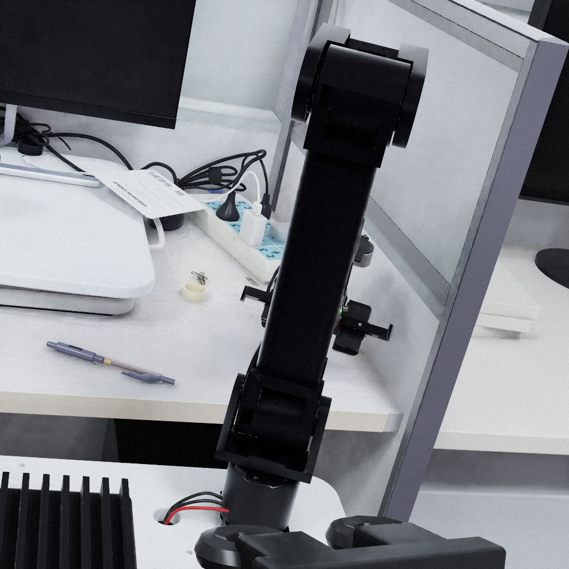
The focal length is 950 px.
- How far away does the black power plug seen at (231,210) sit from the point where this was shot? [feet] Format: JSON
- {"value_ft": 4.6}
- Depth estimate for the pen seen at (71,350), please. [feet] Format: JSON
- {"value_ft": 3.3}
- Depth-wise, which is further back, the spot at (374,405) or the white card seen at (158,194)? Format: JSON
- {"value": "white card seen at (158,194)"}
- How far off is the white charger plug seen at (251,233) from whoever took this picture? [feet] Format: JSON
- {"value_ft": 4.3}
